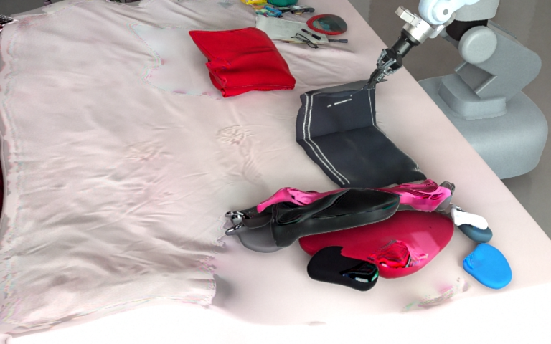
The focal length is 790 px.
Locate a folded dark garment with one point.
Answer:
[342,152]

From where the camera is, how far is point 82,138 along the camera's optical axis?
8.381 feet

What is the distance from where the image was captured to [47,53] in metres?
2.933

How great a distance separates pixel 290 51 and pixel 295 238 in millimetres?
1196

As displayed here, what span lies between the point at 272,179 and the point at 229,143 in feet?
0.804

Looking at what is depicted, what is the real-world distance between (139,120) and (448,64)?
78.78 inches

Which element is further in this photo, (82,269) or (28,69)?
(28,69)

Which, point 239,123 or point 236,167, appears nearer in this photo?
point 236,167

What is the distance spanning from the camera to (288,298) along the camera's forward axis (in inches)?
77.00

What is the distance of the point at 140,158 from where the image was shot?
247.9 cm

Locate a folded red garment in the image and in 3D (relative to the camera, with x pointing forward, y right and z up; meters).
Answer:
(229, 63), at (2.787, -0.160, 0.383)

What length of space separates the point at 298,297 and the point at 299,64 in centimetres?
123.2

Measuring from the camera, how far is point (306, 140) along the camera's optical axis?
252.9 cm

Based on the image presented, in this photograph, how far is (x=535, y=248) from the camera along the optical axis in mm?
2141

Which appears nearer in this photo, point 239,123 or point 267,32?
point 239,123

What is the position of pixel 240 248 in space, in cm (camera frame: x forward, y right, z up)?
(210.3, -9.2, -20.3)

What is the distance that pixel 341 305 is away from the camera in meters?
1.944

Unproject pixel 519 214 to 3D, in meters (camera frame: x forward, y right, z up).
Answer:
(2.257, 0.696, -0.122)

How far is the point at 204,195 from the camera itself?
232.8cm
